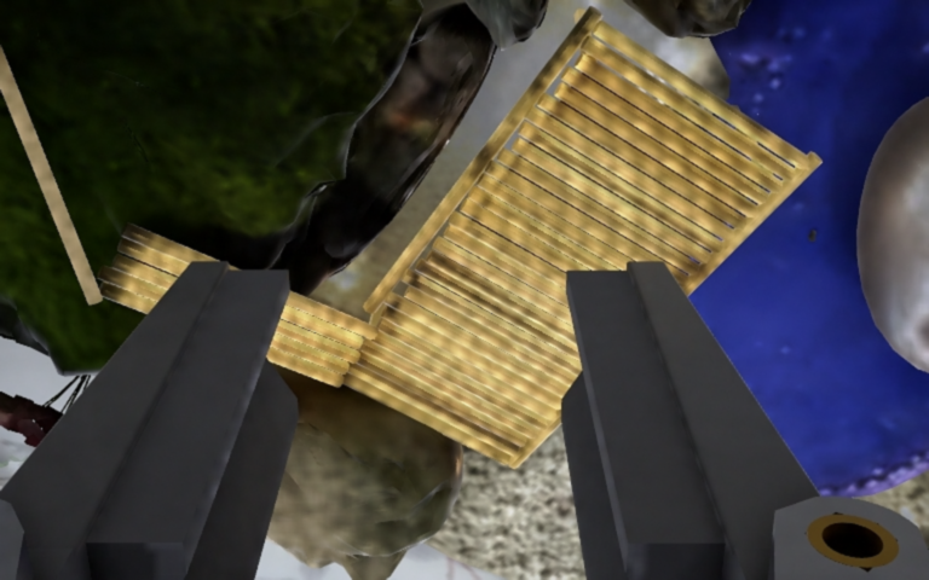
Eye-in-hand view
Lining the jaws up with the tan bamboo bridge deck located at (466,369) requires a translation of 0.005 meters right and 0.050 meters down.
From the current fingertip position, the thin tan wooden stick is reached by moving 0.076 meters left, 0.017 meters up and 0.069 meters forward.
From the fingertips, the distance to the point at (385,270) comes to 0.124 meters.
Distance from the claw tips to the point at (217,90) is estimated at 0.091 meters.
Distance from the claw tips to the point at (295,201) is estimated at 0.090 meters.
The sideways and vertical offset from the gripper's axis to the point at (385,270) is 0.014 meters left and 0.038 meters down.
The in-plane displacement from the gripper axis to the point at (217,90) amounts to 0.042 meters left and 0.014 meters up.
